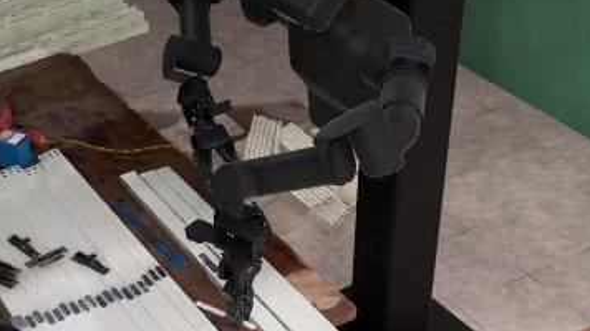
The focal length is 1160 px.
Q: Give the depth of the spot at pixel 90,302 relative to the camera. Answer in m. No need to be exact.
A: 2.5 m.
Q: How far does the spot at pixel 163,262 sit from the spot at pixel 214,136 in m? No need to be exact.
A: 0.3 m.
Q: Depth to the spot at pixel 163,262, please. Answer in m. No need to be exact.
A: 2.6 m.
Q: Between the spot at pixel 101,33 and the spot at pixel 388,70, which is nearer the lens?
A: The spot at pixel 388,70.
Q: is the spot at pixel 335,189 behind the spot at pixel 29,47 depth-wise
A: Yes.
